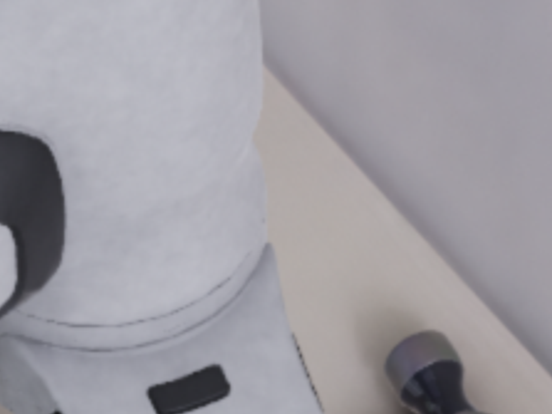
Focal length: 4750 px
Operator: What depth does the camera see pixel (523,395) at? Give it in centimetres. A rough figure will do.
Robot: 148
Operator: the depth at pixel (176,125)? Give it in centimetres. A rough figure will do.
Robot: 120
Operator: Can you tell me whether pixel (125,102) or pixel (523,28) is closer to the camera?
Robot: pixel (125,102)
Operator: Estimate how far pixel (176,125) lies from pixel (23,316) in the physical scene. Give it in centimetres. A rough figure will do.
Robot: 8
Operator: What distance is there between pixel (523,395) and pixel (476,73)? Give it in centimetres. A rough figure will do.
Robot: 11
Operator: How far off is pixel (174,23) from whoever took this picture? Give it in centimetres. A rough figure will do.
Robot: 118
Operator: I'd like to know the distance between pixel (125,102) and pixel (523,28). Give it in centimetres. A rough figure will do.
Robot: 23
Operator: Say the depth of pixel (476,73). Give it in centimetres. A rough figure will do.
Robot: 143
